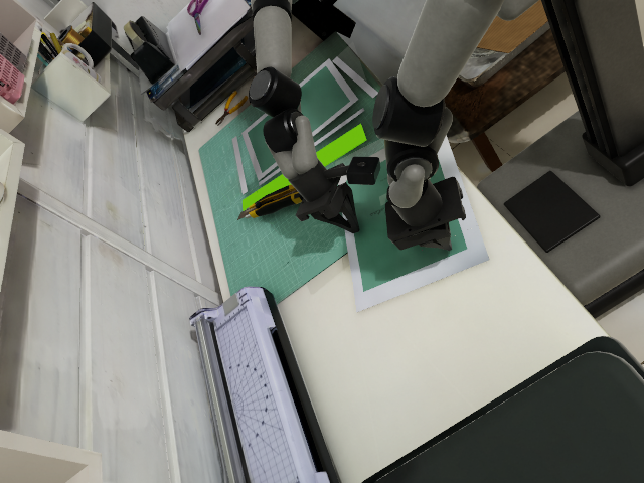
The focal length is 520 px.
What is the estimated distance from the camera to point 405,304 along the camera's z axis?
0.741 metres

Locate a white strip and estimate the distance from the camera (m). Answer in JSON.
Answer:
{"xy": [243, 183], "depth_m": 1.124}

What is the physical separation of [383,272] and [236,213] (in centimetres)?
41.9

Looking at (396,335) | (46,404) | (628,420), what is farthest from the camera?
(396,335)

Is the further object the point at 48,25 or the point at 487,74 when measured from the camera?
the point at 487,74

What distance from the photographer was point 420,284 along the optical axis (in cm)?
73.9

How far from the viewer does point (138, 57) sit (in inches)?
49.23

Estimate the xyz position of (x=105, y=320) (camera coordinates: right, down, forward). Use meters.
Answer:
(-0.320, 0.116, 0.760)

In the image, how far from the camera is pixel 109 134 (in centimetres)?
119.9

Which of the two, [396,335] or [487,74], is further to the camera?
[487,74]

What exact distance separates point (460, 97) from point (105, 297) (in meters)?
1.241

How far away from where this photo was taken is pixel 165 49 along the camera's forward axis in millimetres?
1310

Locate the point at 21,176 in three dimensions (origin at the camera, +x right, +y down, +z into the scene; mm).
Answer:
(-484, -105, 831)

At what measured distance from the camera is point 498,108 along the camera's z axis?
4.917 feet

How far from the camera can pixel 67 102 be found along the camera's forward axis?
107.9 centimetres

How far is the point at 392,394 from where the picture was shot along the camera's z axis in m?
0.682

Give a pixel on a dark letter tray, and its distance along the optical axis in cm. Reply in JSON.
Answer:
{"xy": [246, 70], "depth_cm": 133.9}

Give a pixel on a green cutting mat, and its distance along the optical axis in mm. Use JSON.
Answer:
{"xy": [254, 257], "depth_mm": 984}

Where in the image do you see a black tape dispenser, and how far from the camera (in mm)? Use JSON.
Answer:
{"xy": [154, 54], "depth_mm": 1258}

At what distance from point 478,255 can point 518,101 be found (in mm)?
938

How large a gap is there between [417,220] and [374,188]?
0.802 feet
